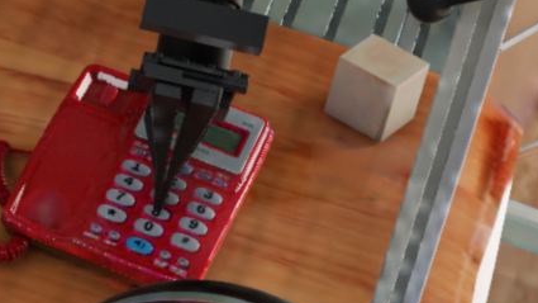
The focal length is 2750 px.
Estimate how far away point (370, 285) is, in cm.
218.5
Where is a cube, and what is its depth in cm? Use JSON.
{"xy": [370, 91], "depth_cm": 233.9}
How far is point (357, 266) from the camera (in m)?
2.20
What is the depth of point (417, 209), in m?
1.76
